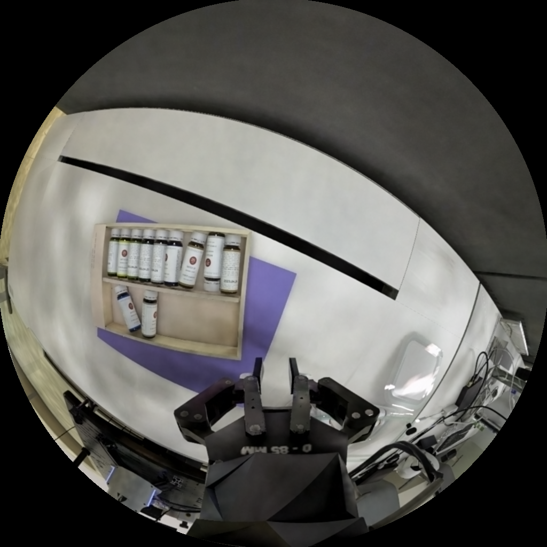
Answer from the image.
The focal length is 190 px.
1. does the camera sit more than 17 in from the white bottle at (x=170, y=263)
no
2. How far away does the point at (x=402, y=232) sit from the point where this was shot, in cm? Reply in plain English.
The point at (x=402, y=232) sits 28.2 cm from the camera.
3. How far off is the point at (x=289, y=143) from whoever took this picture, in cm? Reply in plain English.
In camera coordinates, the point at (x=289, y=143) has a depth of 25.9 cm.
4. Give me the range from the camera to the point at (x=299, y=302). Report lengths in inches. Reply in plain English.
The distance between the lens and the point at (x=299, y=302) is 10.9 in.
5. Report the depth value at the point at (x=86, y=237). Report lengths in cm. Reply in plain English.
Along the camera's viewing axis, the point at (x=86, y=237) is 24.3 cm out.
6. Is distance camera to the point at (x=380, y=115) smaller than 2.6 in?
no
